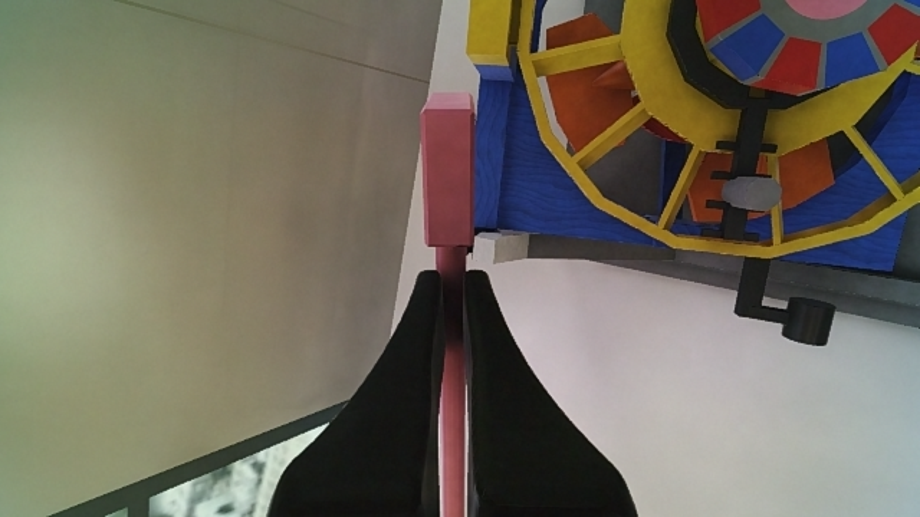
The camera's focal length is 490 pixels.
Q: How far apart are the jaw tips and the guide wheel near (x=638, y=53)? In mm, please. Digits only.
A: 169
